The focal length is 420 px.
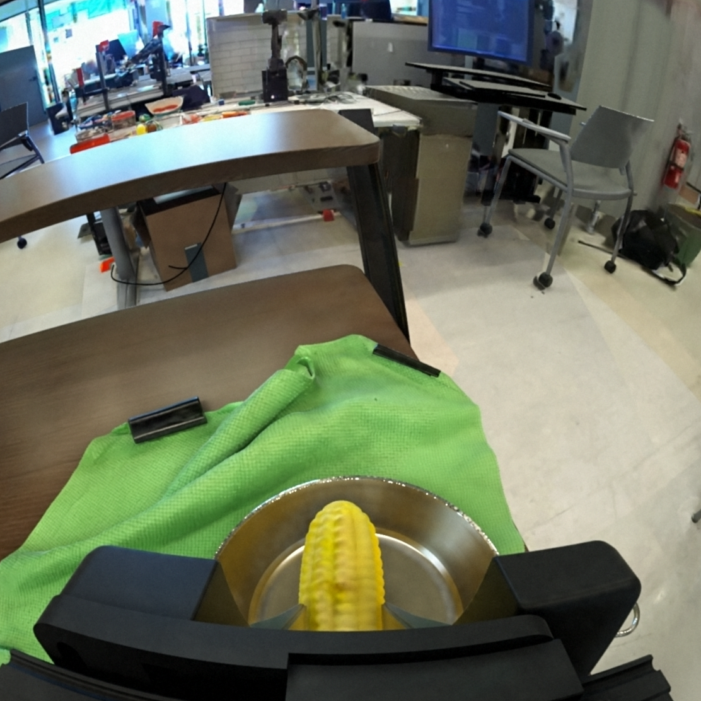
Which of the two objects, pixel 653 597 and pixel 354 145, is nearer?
pixel 354 145

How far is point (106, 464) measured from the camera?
0.720ft

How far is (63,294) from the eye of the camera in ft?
4.982

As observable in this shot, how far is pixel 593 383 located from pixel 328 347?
1.272m

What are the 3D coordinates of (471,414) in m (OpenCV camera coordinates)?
(0.076, 0.040, 0.252)

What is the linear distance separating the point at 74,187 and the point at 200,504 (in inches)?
8.59

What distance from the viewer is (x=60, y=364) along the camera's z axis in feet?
0.918

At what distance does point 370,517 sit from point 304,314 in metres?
0.178

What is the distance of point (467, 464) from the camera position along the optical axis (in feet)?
0.751

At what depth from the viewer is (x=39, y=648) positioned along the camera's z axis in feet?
0.433

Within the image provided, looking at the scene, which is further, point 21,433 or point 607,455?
point 607,455

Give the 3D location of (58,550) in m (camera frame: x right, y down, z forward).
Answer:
(-0.149, 0.102, 0.159)

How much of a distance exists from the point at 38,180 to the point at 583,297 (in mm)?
1858

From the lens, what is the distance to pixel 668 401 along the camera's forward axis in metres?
1.196

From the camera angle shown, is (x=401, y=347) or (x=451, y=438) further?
(x=401, y=347)

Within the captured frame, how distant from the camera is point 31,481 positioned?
8.06 inches

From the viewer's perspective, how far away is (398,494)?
19.5 cm

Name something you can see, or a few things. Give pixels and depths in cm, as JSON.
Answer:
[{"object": "yellow corn", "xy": [352, 599], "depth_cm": 12.5}]
